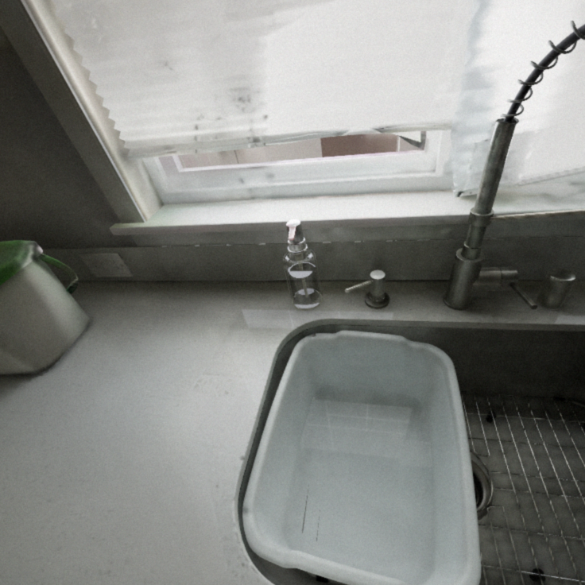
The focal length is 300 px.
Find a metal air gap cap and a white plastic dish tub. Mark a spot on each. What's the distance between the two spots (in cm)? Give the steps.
Metal air gap cap: pixel (553, 280), depth ≈ 53.3 cm
White plastic dish tub: pixel (345, 474), depth ≈ 56.8 cm
Gap across the image ≈ 52.2 cm
Depth gap = 56.8 − 53.3 = 3.5 cm
Total distance = √(gap across the image² + depth gap²) = √(52.2² + 3.5²) = 52.3 cm
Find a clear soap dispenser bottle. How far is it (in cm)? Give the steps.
Location: (304, 277)
Edge pixels: (283, 268), (317, 261)
Apparent span = √((317 − 283)² + (268 − 261)²) = 35 px
True span ≈ 6.7 cm
Distance = focal length × true span / apparent span = 300 × 6.7 / 35 = 57.4 cm
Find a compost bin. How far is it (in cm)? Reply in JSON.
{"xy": [21, 322], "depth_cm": 54.2}
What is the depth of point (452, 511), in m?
0.43
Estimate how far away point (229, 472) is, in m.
0.42
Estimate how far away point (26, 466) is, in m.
0.46
